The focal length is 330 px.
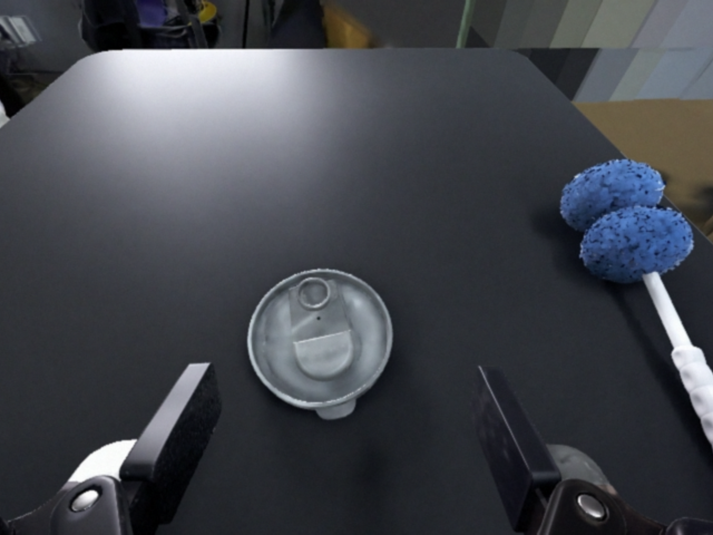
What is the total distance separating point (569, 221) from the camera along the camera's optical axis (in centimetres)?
26.1

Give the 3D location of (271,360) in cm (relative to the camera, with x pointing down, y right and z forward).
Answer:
(5.5, -5.0, 19.6)

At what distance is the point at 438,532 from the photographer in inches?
6.07

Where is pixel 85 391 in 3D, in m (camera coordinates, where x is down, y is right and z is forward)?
(0.072, -0.158, 0.192)

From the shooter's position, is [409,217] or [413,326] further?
[409,217]

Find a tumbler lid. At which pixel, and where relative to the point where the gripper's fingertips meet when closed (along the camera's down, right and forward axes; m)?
(305, 354), offset (0.017, -0.025, 0.070)

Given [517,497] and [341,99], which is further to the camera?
[341,99]

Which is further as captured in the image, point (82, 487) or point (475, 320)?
point (475, 320)

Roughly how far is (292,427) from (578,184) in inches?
10.18

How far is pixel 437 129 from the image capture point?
0.381m

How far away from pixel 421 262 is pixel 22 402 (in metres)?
0.263

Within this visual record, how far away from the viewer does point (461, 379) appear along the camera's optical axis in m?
0.199

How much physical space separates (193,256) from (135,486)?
20.7 cm

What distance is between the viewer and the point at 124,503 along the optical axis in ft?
0.219

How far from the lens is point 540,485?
0.238ft

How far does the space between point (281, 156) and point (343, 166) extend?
0.067 m

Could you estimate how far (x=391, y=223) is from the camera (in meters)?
0.283

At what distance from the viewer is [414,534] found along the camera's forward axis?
154 millimetres
